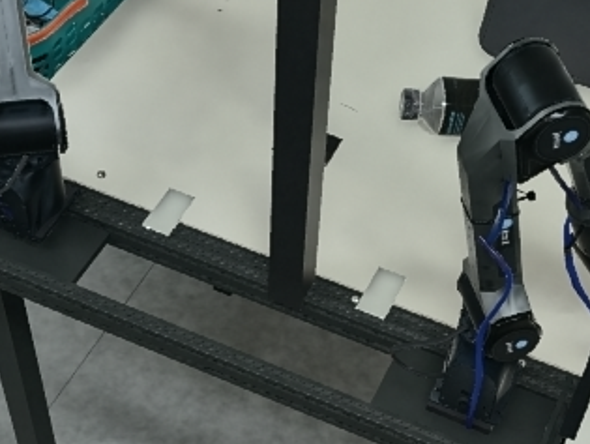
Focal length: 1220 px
1. Guess how far point 139,36 is from the lens. (Unit: centimetres) A rough figure will do. Spell it out.
one hundred seventy centimetres
2. Work out how far point 103,323 is from the camera's viewpoint. (Unit: centimetres) A rough figure will do. Spell it out.
one hundred thirty-nine centimetres
3. What's the camera depth reading for point 79,197, in centimetres? A rough figure will do. Spell it out.
one hundred forty-nine centimetres
4. Find the distance between point 495,336 and the camera. (Unit: centimetres) A rough figure will do. Spell it out.
one hundred twenty centimetres
5. camera to point 163,441 distance pls
(Unit: centimetres) A rough figure will do. Spell it out.
two hundred twenty-five centimetres
6. Going by depth from the camera, is point 139,109 the nearer one relative to point 130,439? Return a boolean.
true
